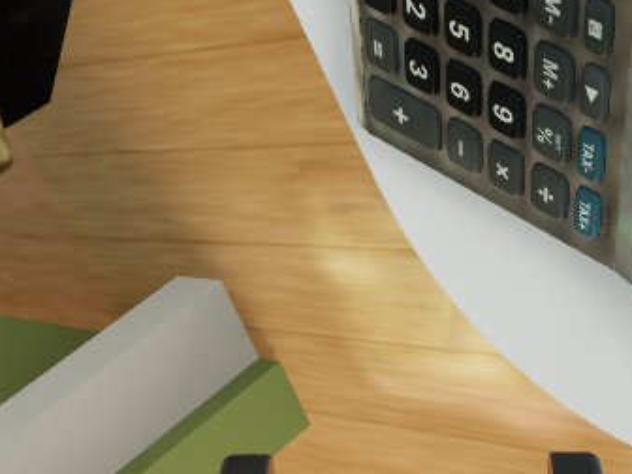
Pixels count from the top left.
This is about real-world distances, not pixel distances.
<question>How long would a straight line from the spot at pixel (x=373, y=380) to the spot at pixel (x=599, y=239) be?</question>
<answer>about 166 cm</answer>
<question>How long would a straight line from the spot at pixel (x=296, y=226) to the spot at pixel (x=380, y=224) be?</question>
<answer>about 17 cm</answer>
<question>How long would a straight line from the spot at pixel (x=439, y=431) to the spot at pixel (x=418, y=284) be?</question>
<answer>about 25 cm</answer>
